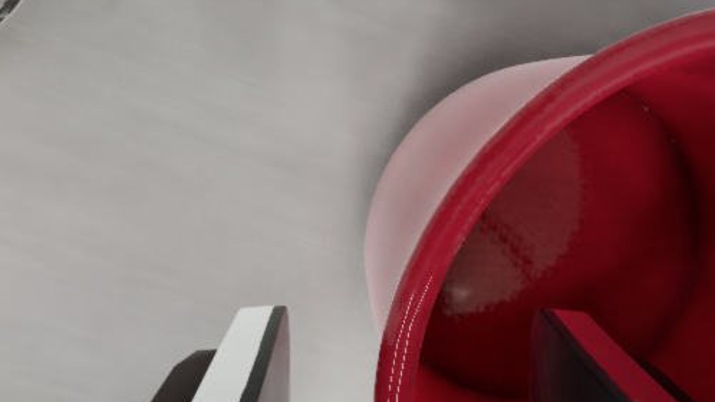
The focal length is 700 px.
Query: State how much farther from the camera point (508, 198) is than point (474, 129). Measure in cm. Round it. Reply in plain English.
Result: Point (508, 198) sits 5 cm further back.
Query: Depth to point (63, 270), please. Measure in cm. Round it. Reply in plain English.
Result: Approximately 16 cm.
Query: So how far away from us is point (348, 78) in this picture, in cm? Round it. Reply in plain English.
Result: 15 cm.
